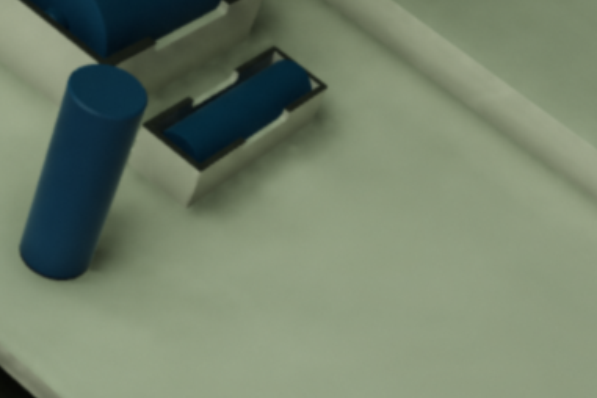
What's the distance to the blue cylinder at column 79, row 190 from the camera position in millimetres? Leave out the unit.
266

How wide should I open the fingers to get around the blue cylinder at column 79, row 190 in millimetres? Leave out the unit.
16

